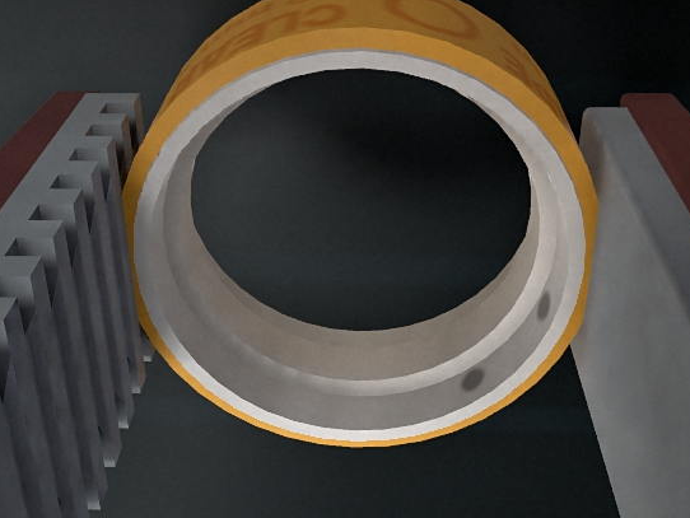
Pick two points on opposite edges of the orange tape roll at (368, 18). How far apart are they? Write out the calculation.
True size ≈ 3.2 cm
Edge pixels: (128, 243), (591, 182)
Size in pixels = √((591 - 128)² + (243 - 182)²) = 467 px
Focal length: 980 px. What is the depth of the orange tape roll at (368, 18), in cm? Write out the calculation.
Depth = focal length × true size / size in pixels = 980 × 3.2 / 467 = 6.7 cm
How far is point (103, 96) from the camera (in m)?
0.07
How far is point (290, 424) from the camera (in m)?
0.08
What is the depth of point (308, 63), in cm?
6.2
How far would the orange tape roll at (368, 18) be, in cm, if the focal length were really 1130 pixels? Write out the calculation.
Depth = focal length × true size / size in pixels = 1130 × 3.2 / 467 = 7.7 cm
